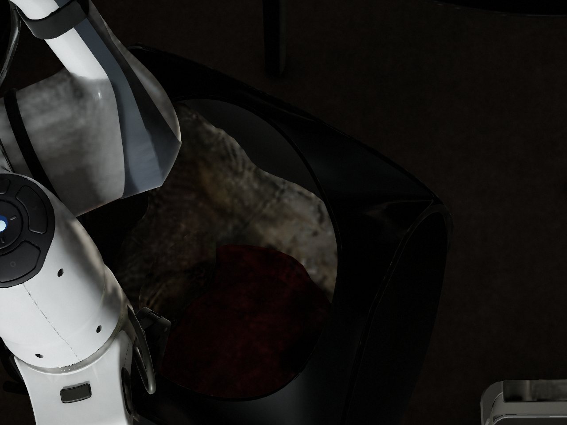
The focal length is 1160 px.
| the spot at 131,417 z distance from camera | 0.8 meters |
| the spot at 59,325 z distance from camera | 0.7 meters |
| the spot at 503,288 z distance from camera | 1.6 meters |
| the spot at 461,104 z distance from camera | 1.7 meters |
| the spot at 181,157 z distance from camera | 1.3 meters |
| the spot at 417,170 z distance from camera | 1.6 meters |
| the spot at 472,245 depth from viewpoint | 1.6 meters |
